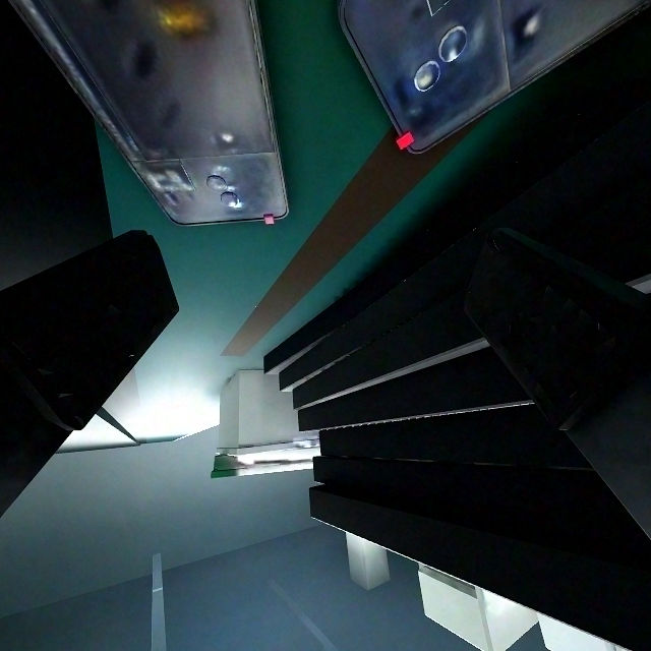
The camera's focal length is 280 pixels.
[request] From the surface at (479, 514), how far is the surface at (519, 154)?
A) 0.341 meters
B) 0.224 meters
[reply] B
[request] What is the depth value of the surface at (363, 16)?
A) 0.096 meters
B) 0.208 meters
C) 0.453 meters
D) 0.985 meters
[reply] A
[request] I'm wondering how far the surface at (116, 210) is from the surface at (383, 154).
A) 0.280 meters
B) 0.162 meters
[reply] B
